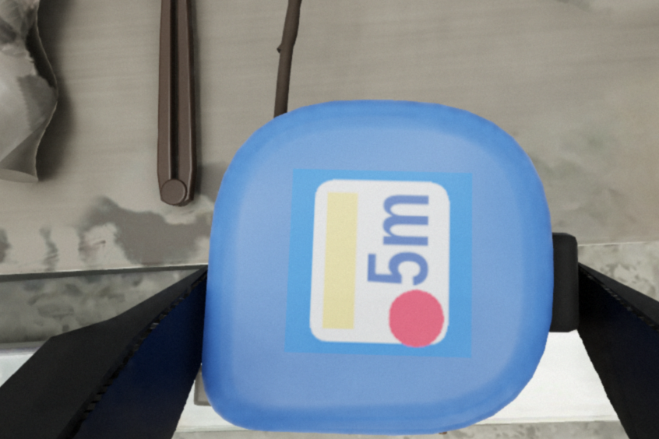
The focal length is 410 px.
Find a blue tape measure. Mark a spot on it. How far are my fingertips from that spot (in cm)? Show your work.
Where the fingertips would meet: pixel (392, 257), depth ≈ 8.9 cm
Blue tape measure: pixel (337, 265), depth ≈ 6.7 cm
Forward = object depth − fingertip depth = 6.7 − 8.9 = -2.2 cm
Right of the fingertips ≈ -1.0 cm
Down from the fingertips ≈ -0.1 cm
Total distance = √(forward² + right² + down²) = √((-2.2)² + (-1.0)² + (-0.1)²) = 2.4 cm
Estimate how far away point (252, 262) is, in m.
0.07
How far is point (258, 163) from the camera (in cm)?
6.9
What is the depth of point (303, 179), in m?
0.07
